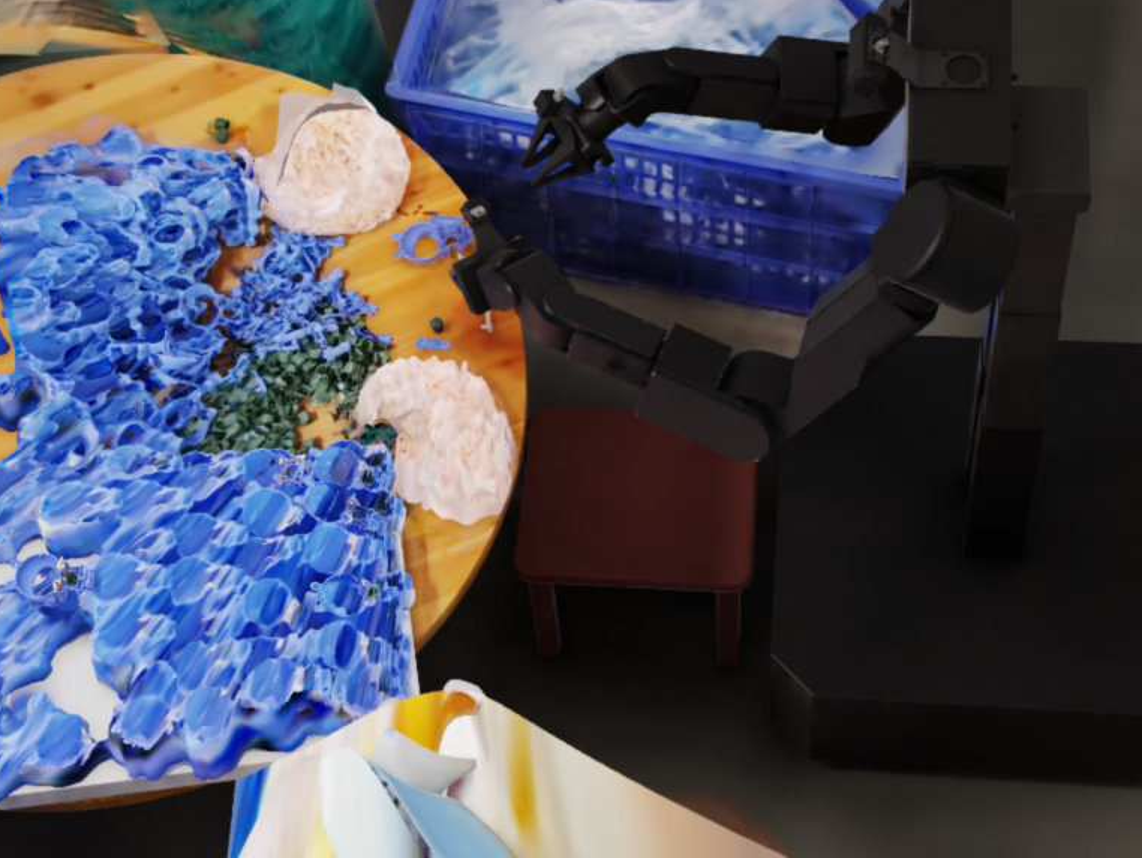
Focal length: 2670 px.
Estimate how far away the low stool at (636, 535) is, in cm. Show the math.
Real span ≈ 33.6 cm
Opposite edges: (517, 529), (753, 542)
Apparent span = √((753 − 517)² + (542 − 529)²) = 236 px
Depth = focal length × real span ÷ apparent span = 2670 × 33.6 ÷ 236 = 380.1 cm
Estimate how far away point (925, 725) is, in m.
3.736
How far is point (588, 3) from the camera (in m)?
4.274
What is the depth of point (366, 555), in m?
3.227
